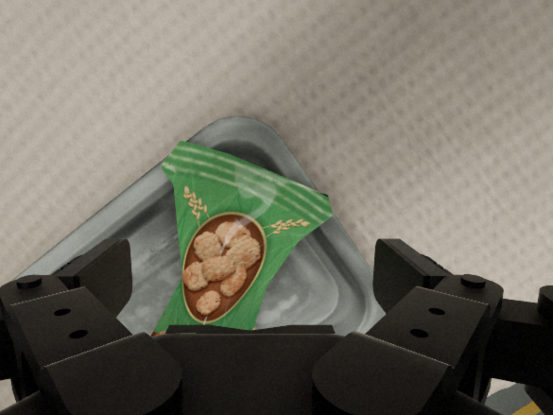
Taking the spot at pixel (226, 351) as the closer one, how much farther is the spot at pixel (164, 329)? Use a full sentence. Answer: The difference in camera distance, the spot at pixel (164, 329) minus the spot at pixel (226, 351), is 20.3 centimeters.
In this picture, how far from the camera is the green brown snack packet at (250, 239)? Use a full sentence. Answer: The camera depth at the green brown snack packet at (250, 239) is 24.0 centimeters.
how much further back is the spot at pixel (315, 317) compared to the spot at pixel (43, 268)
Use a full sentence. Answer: From the viewpoint, the spot at pixel (315, 317) is farther than the spot at pixel (43, 268) by approximately 3.9 centimeters.
